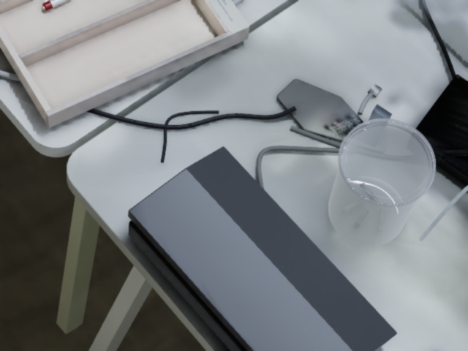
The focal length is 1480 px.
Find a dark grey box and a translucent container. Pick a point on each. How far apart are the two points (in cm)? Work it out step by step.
Dark grey box: at (224, 259), depth ≈ 168.4 cm
Translucent container: at (390, 156), depth ≈ 166.8 cm
Difference across the image ≈ 22.0 cm
Depth difference = 168.4 - 166.8 = 1.6 cm
Total distance = √(difference across the image² + depth difference²) = √(22.0² + 1.6²) = 22.1 cm
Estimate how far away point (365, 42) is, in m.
1.896
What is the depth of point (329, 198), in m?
1.791
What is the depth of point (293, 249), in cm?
170.6
